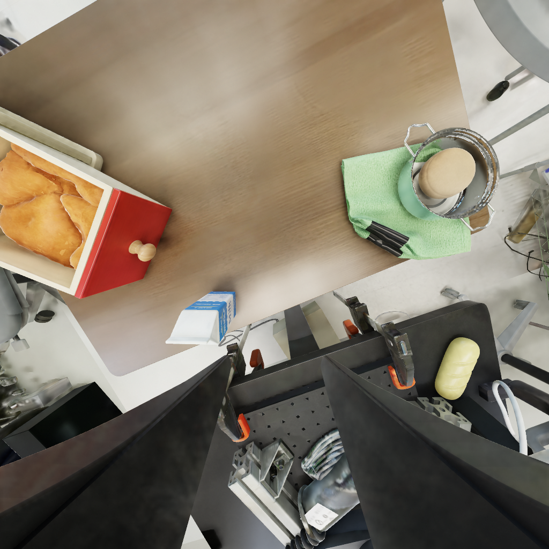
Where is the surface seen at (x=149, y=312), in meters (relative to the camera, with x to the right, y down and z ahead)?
(-0.196, 0.060, 0.253)

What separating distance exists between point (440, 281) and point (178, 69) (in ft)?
4.53

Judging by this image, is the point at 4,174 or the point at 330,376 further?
the point at 4,174

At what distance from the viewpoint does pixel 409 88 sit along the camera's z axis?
20.5 cm

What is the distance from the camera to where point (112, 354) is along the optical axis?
0.26m

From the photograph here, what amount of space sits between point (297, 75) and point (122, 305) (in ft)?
1.32

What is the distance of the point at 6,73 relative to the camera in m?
0.21

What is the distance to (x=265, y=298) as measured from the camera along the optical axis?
0.25m

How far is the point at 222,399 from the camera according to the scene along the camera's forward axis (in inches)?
3.43

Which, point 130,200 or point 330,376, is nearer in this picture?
point 330,376

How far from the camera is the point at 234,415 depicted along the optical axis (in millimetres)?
248

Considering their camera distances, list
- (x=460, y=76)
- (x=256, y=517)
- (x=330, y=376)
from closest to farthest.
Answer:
(x=330, y=376)
(x=256, y=517)
(x=460, y=76)

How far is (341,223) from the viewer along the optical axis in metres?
0.23

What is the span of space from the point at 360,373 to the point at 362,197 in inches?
10.11

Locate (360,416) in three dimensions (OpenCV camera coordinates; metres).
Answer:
(0.031, 0.051, 0.059)

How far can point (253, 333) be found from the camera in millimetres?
1021

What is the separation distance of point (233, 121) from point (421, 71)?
24.4cm
